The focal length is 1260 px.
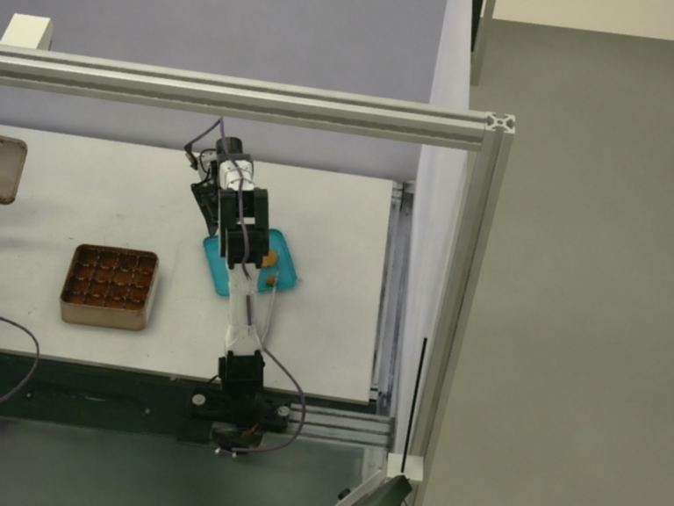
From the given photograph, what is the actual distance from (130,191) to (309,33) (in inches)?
22.39

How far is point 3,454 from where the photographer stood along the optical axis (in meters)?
2.424

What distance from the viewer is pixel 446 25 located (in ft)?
8.708

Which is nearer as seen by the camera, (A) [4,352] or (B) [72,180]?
(A) [4,352]

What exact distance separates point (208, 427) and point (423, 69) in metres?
0.961

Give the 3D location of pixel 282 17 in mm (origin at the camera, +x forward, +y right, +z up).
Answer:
(2823, -123, 527)

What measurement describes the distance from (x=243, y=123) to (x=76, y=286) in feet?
1.978

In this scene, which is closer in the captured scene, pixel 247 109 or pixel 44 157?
pixel 247 109

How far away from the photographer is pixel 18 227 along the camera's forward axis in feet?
9.413

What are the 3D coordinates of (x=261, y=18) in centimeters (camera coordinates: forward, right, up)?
(283.2, -17.0, 52.4)

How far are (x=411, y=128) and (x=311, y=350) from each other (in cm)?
106.7

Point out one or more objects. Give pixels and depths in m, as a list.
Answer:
- brown box [110, 314]: 2.646 m

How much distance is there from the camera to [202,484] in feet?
7.926

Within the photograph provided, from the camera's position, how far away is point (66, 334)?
2656 millimetres

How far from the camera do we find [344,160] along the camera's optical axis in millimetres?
3091

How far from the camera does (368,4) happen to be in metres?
2.776

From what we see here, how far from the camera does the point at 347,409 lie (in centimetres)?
259.5

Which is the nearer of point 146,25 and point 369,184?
point 146,25
